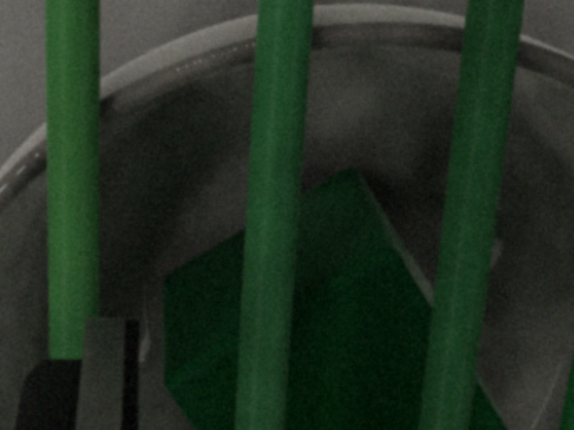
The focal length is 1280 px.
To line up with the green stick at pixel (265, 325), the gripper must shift left.
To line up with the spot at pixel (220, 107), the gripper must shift left.
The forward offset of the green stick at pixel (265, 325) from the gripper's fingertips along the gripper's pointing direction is 30 mm.
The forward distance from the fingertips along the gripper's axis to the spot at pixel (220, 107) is 102 mm.
